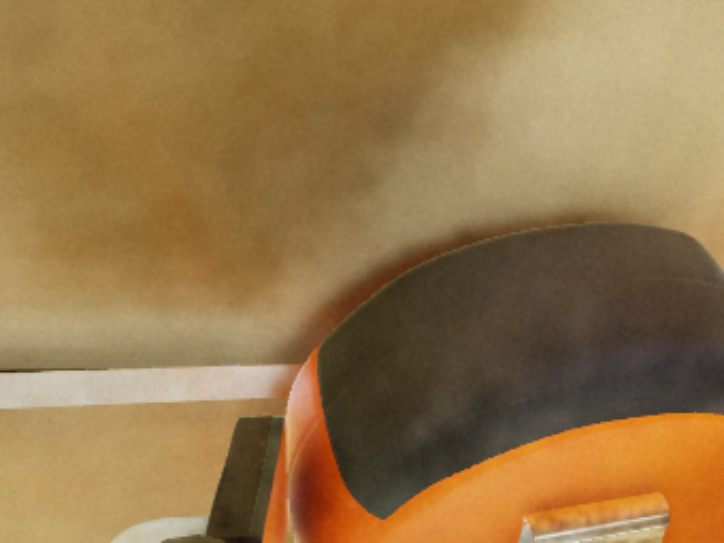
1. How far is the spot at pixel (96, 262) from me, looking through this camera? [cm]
15.4 cm
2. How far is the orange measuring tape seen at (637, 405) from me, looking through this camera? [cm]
13.0 cm
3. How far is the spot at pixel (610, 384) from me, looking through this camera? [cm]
12.9 cm
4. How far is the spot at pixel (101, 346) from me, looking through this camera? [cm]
16.4 cm
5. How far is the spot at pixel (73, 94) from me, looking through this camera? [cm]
13.7 cm
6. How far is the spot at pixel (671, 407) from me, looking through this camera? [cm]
13.1 cm
